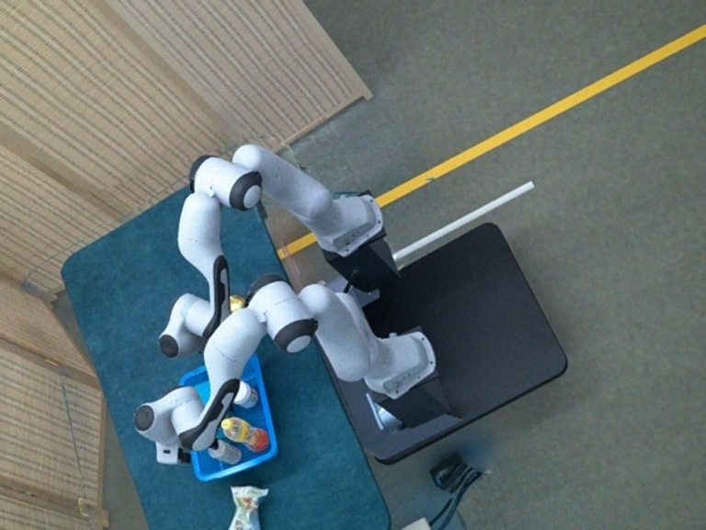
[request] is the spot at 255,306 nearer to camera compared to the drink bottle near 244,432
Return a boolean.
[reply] true
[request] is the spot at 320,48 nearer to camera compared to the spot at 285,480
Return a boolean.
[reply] false
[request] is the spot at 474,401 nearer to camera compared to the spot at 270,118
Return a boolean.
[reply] true
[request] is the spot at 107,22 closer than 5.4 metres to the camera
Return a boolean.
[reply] true
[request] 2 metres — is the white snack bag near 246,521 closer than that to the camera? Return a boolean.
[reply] false
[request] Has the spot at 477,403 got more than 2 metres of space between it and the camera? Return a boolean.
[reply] true
